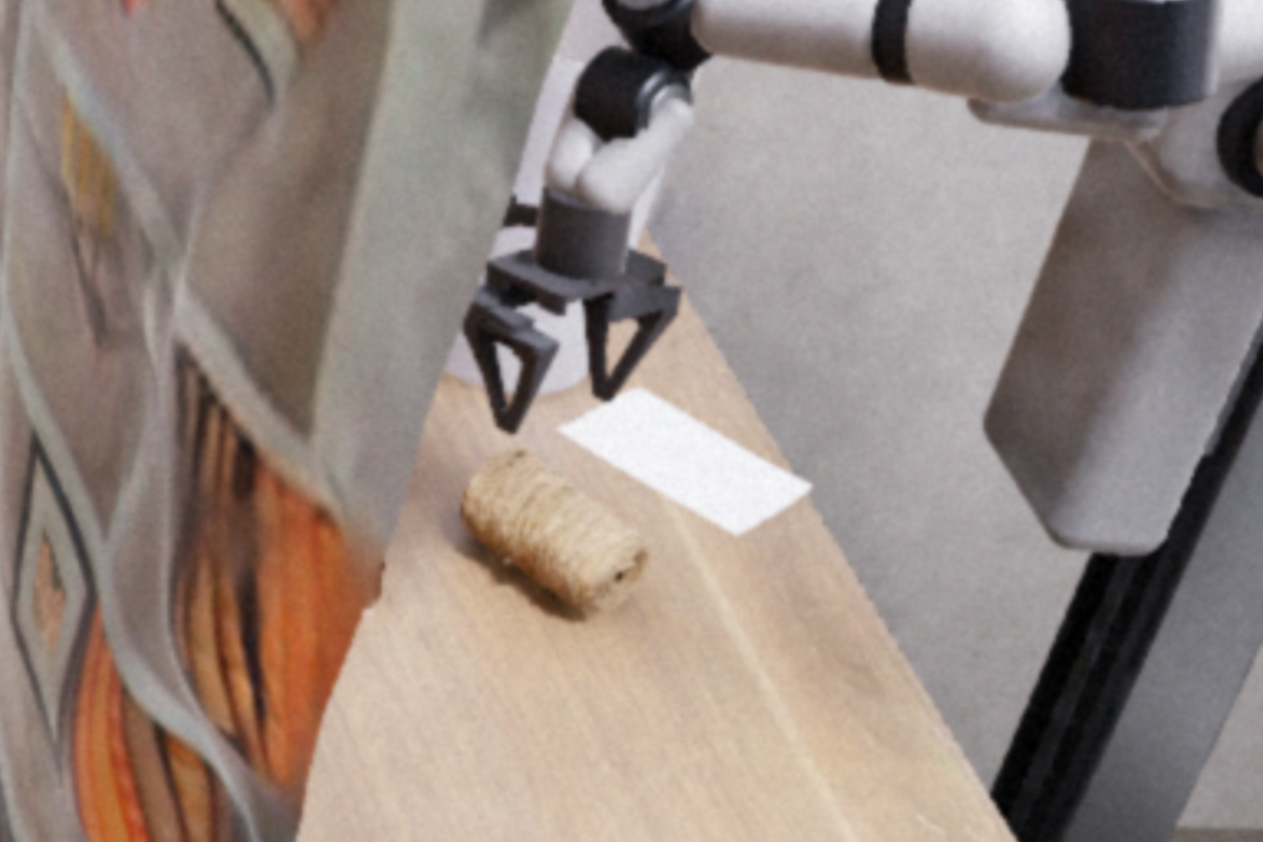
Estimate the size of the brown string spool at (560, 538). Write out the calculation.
Real size ≈ 12.4 cm
Edge pixels: (475, 473), (629, 591)
Apparent size = √((629 − 475)² + (591 − 473)²) = 194 px
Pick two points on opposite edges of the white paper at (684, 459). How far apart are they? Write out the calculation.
Real size ≈ 15.5 cm
Edge pixels: (595, 408), (778, 513)
Apparent size = √((778 − 595)² + (513 − 408)²) = 211 px
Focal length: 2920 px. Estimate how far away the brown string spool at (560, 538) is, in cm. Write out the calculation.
Distance from the camera = focal length × real size / apparent size = 2920 × 12.4 / 194 = 186.6 cm
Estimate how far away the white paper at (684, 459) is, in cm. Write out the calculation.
Distance from the camera = focal length × real size / apparent size = 2920 × 15.5 / 211 = 214.5 cm
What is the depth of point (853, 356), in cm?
287.7
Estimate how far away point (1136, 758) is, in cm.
224.8
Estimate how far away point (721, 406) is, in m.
2.124
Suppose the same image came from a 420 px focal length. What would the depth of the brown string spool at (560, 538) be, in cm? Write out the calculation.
Distance from the camera = focal length × real size / apparent size = 420 × 12.4 / 194 = 26.8 cm
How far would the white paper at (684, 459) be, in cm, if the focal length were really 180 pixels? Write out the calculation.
Distance from the camera = focal length × real size / apparent size = 180 × 15.5 / 211 = 13.2 cm
